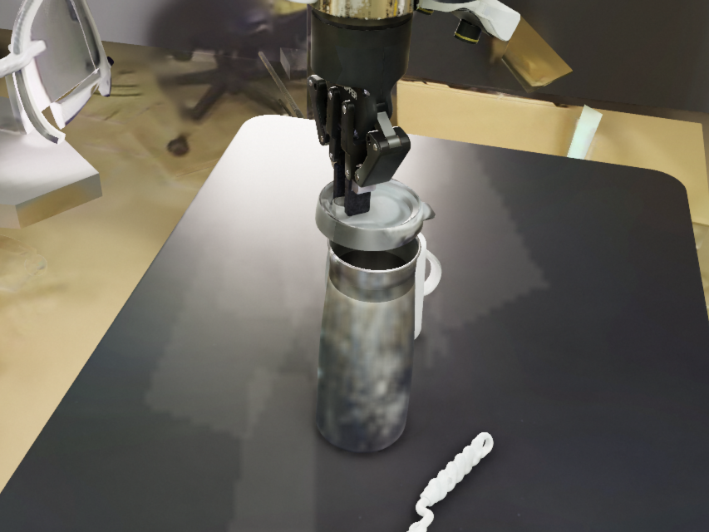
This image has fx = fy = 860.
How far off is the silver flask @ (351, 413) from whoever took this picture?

Estimated at 831 mm.

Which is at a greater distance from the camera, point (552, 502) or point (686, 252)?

Point (686, 252) is the farther one.

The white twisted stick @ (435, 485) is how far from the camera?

It's 818 mm away.

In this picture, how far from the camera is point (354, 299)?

Approximately 755 mm.

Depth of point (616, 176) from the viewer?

The camera is 1313 mm from point (616, 176).

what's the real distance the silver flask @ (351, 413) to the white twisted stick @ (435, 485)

Close to 104 mm.

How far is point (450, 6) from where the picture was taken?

627 mm, roughly.

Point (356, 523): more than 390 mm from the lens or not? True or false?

True.

